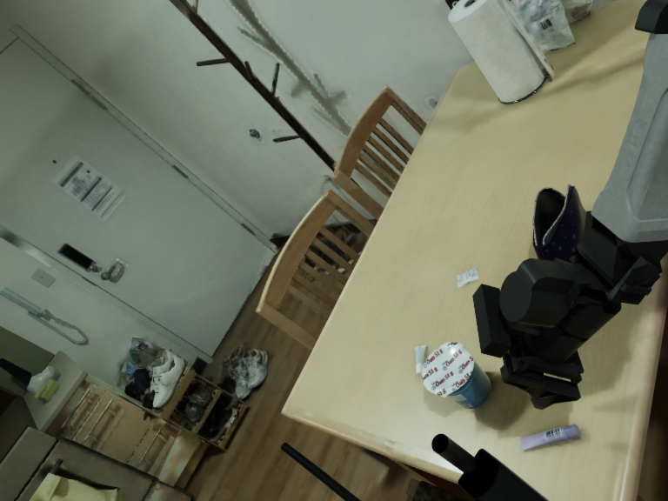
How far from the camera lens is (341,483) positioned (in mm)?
1865

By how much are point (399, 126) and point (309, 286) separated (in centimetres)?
94.9

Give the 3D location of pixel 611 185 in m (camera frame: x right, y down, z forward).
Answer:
(0.277, -0.065, 0.467)

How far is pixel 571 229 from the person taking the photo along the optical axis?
2.565 feet

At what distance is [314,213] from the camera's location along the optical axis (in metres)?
1.50

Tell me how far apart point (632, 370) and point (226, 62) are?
5.592 feet

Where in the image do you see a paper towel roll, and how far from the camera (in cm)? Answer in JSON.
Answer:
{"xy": [515, 48], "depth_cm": 118.7}

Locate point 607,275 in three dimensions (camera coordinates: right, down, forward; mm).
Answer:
(283, 26, 483)

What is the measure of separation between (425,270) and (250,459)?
169.7 centimetres

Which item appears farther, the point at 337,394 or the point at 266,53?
the point at 266,53

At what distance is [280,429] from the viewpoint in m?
2.32

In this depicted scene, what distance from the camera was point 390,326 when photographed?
1.07 meters

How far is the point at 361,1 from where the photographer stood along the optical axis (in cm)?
162.7

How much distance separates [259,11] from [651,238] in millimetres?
1787

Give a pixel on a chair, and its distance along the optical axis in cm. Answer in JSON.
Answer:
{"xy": [373, 110], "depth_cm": 172.3}

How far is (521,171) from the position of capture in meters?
1.10

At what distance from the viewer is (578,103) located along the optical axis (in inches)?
43.75

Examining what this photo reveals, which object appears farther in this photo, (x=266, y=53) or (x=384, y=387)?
(x=266, y=53)

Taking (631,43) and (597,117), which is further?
(631,43)

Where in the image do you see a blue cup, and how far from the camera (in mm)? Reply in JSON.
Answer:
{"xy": [448, 365], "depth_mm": 792}
